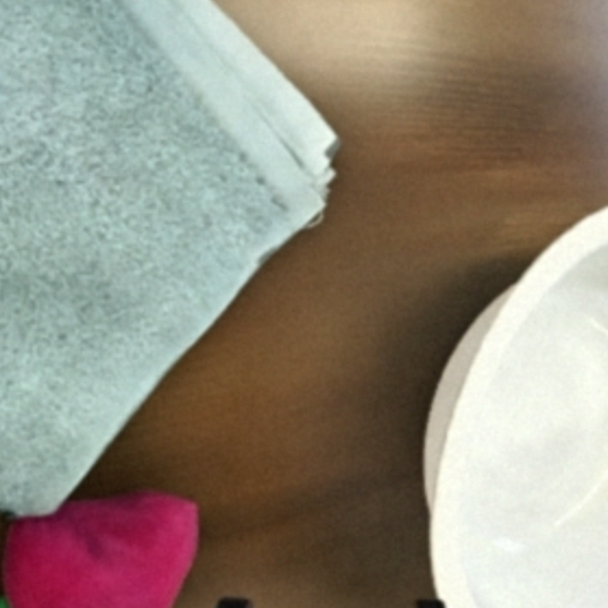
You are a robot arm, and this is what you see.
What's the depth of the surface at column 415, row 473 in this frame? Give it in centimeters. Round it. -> 28 centimeters
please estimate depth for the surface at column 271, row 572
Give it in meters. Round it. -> 0.26 meters
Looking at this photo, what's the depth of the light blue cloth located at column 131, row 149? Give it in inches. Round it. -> 8 inches
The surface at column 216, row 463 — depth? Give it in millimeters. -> 242 millimeters
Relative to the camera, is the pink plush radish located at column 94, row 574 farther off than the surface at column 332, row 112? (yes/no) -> No
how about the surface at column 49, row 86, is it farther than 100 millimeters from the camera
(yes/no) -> Yes
